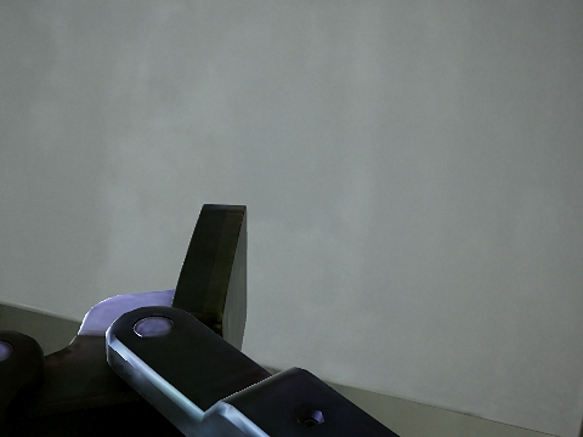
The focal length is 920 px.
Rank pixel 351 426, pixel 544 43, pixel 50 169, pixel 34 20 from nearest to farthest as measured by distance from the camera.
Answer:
pixel 351 426
pixel 544 43
pixel 34 20
pixel 50 169

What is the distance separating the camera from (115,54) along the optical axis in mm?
314

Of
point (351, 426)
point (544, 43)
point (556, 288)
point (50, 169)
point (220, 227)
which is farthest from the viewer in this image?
point (50, 169)

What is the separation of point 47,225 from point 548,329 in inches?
7.36

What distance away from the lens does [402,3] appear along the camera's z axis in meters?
0.27

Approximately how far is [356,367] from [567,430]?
2.98 inches

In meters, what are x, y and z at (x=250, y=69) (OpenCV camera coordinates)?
(-0.013, -0.048, 0.299)

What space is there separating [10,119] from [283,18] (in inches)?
4.52

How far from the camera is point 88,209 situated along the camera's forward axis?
343 mm

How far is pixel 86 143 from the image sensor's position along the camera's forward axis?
33.2cm

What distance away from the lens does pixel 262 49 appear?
0.29 metres

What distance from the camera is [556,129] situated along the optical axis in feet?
0.90

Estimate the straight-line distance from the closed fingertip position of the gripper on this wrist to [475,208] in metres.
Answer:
0.12

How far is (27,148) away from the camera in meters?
0.34

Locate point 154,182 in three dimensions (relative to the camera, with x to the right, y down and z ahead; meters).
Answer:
(-0.048, -0.013, 0.329)

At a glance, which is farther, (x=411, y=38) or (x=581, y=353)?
(x=581, y=353)

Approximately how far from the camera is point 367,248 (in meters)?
0.31

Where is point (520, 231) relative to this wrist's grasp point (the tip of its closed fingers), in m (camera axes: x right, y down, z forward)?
(0.037, 0.001, 0.118)

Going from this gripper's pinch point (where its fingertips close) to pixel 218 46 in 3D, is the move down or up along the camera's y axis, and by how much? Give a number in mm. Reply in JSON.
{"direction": "up", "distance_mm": 59}

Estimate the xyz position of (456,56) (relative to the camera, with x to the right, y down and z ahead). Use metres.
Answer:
(0.049, -0.049, 0.275)

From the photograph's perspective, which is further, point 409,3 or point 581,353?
point 581,353

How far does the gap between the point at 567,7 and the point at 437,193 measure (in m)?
0.07

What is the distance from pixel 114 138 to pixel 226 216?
0.614ft

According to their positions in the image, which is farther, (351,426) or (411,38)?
(411,38)

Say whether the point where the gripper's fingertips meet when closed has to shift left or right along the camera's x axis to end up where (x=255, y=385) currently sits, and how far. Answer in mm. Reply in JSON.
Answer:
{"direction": "left", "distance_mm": 39}

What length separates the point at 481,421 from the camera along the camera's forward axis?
3.947 feet

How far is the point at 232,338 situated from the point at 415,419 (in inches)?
44.78
